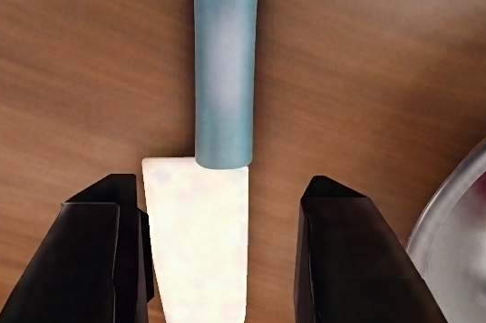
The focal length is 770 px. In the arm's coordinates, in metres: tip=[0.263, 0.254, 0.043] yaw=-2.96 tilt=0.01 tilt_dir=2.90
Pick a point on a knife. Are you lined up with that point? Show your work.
Knife: pixel (193, 260)
Where the gripper would land: (219, 87)
Gap right in the image ≈ -0.006 m
Gap up in the image ≈ -0.056 m
Image right, in the arm's axes = (cos(yaw), sin(yaw)) = (cos(-2.96), sin(-2.96)) = (-0.984, -0.181)
Image up, in the arm's axes = (-sin(yaw), cos(yaw)) = (0.181, -0.984)
Move = gap right × image right + gap up × image up = -0.006 × (-0.984, -0.181) + (-0.056) × (0.181, -0.984) = (-0.004, 0.056) m
Target = tip + move = (0.263, 0.254) + (-0.004, 0.056) = (0.259, 0.310) m
Length of the move = √((-0.004)² + 0.056²) = 0.056 m
Lined up (within 0.02 m)? 0.056 ≥ 0.02, so no
